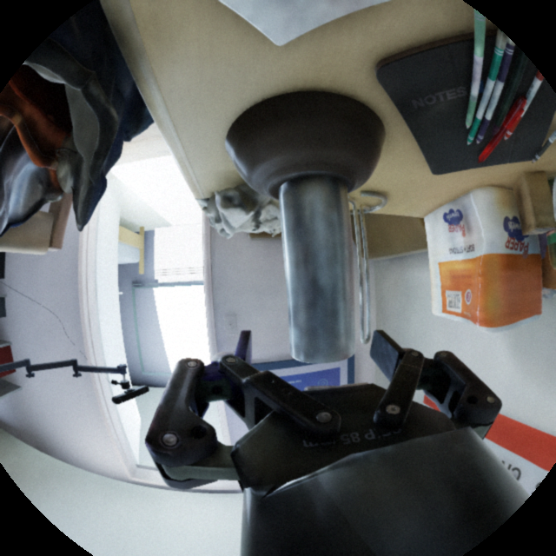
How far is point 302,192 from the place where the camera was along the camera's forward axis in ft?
0.712

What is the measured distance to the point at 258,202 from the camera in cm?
36.7

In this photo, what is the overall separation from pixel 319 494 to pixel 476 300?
19.38 inches

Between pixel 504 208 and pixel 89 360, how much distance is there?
1998 mm

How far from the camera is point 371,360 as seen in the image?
1.358 metres

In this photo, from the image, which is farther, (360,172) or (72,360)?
(72,360)

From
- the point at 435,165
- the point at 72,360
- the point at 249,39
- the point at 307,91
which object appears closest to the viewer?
the point at 249,39

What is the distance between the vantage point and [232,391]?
103 millimetres

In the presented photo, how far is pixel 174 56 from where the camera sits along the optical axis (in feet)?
0.330

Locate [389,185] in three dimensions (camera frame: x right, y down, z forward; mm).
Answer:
(210, -174, 373)

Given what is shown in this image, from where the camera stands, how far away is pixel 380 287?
1.315 meters

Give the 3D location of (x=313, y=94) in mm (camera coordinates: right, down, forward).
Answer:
(31, -162, 155)

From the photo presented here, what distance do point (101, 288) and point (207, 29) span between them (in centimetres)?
182.5

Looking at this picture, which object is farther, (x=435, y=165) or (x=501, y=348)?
(x=501, y=348)

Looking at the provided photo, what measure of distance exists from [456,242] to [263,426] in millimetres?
568

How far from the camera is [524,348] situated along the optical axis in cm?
39.0

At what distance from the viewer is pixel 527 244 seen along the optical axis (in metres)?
0.279
